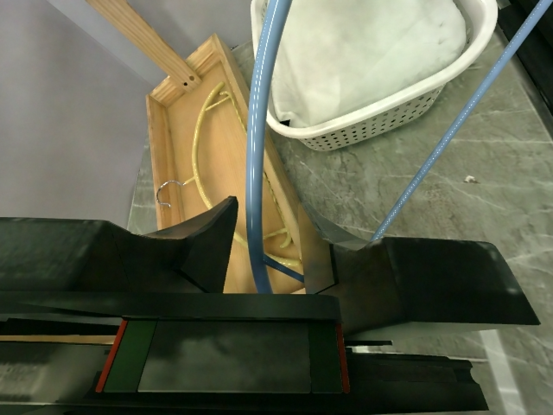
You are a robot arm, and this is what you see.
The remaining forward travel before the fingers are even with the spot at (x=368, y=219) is 2.0 in.
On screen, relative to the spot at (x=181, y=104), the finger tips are lower.
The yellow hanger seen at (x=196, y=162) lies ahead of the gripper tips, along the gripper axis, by 7.5 in.
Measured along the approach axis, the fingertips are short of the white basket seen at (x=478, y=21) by 6.5 in.
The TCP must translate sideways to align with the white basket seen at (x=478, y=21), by 7.3 in right.
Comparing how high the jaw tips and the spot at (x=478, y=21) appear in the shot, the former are lower.
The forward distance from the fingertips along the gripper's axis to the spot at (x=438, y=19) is 7.4 in.
